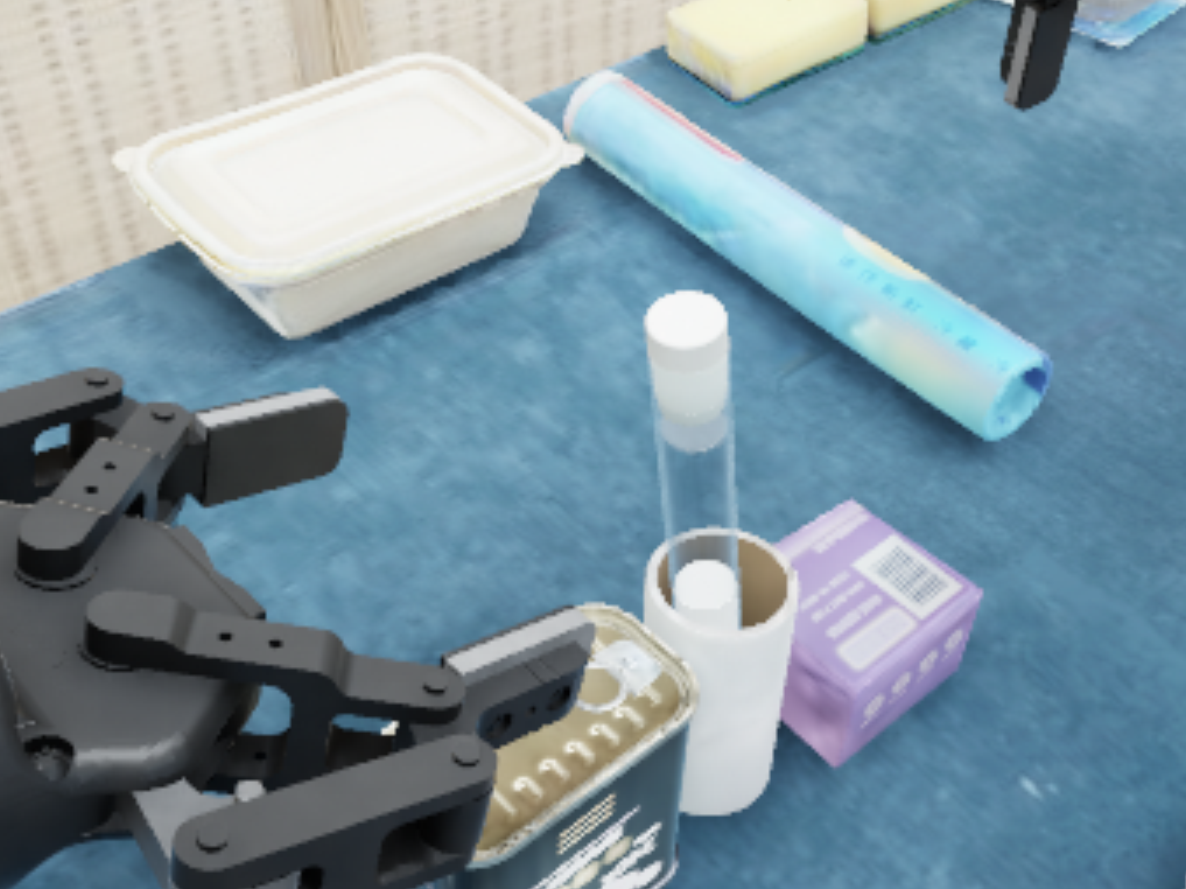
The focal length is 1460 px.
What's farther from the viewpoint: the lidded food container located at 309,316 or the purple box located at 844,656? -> the lidded food container
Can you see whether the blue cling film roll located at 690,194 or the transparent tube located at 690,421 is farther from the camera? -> the blue cling film roll
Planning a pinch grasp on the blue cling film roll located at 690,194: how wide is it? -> 4.5 centimetres
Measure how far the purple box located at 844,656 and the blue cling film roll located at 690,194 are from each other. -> 30.6 centimetres
